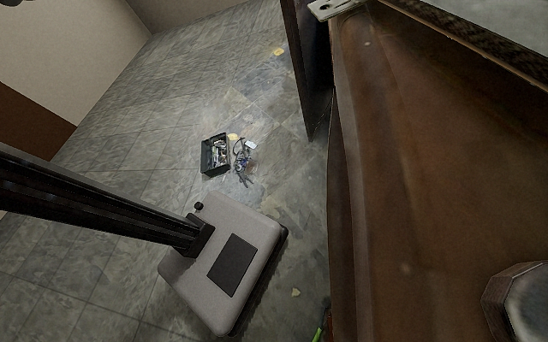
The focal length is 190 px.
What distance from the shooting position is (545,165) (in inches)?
3.24

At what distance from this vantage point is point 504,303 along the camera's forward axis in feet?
0.20

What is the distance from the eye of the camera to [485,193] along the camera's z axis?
0.08m

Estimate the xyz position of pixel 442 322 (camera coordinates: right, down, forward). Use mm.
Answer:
(60, 54, 67)

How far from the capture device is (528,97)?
3.88 inches

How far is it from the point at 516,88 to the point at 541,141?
0.117 feet

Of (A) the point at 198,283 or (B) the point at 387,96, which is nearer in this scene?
(B) the point at 387,96

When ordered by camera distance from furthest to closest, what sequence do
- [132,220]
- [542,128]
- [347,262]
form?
1. [132,220]
2. [347,262]
3. [542,128]

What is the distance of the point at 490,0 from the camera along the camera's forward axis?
4.32 inches

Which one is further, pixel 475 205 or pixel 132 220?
pixel 132 220

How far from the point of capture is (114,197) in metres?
0.52

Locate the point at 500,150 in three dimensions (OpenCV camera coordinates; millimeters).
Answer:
(108, -10, 91)

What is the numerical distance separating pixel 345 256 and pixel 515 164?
126 mm

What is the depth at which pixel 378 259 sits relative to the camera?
0.09 meters

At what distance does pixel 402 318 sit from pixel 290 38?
0.84 metres

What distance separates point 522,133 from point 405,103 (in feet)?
0.17

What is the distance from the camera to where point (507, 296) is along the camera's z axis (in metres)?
0.06

